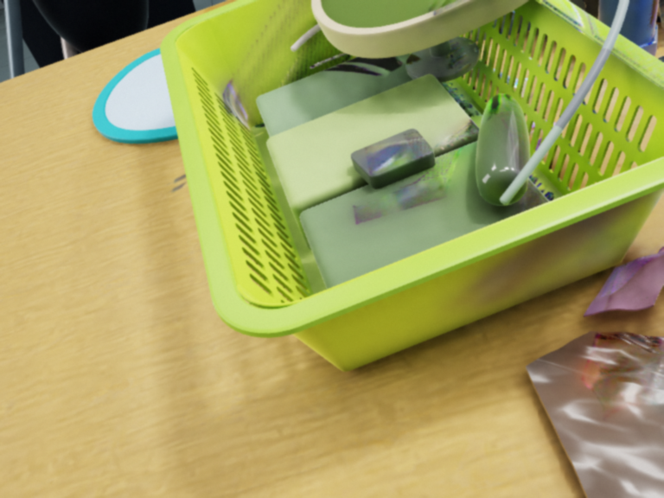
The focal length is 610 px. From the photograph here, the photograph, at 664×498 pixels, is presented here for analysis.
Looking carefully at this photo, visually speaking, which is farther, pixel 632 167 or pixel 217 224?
pixel 632 167

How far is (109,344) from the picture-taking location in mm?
324

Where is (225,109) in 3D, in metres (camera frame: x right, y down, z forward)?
(-0.068, -0.089, 0.386)

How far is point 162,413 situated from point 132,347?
4.9 centimetres

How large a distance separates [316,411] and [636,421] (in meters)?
0.13

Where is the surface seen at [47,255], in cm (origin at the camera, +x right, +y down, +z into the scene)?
(-18.3, 0.4, 39.0)

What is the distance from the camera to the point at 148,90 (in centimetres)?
49.4

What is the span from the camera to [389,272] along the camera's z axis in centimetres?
20.7

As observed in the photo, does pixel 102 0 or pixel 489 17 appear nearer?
pixel 489 17

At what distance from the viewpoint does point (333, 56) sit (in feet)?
1.30

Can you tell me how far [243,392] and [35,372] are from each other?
0.409 ft

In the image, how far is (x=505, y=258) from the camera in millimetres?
233

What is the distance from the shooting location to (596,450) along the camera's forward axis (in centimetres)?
21.9

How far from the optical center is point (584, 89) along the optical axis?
243 millimetres

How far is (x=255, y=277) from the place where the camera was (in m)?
0.24

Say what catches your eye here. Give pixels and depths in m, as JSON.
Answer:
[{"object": "small grey block", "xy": [411, 156], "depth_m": 0.288}, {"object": "purple wrapper", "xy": [635, 286], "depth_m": 0.252}]

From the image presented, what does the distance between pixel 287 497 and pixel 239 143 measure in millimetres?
203
